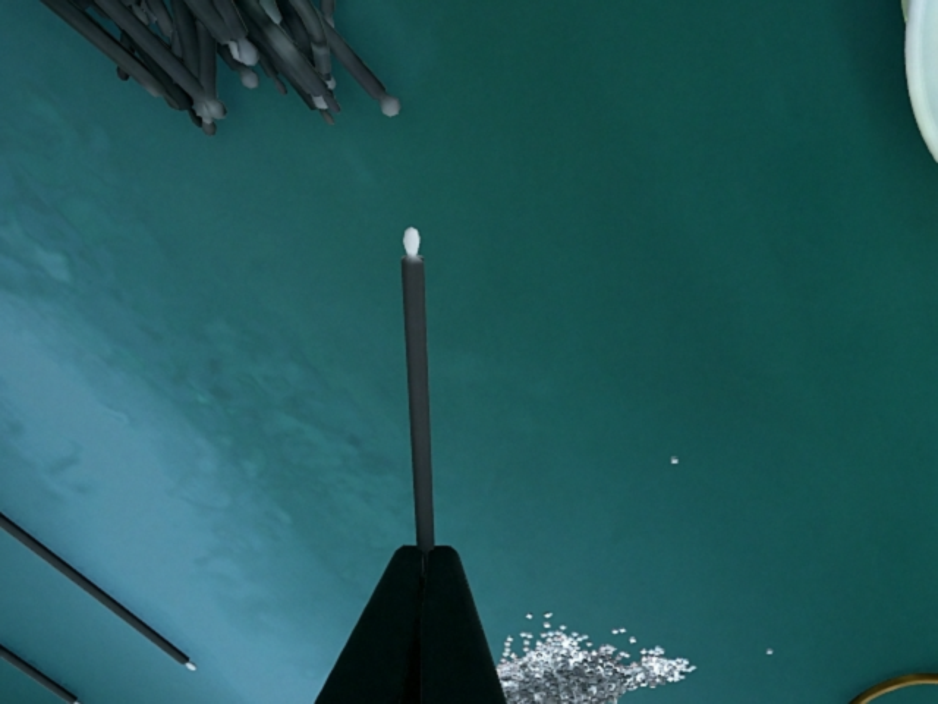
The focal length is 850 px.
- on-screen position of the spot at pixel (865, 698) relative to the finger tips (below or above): Below
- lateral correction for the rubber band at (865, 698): Right
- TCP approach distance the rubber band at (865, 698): 3.5 cm
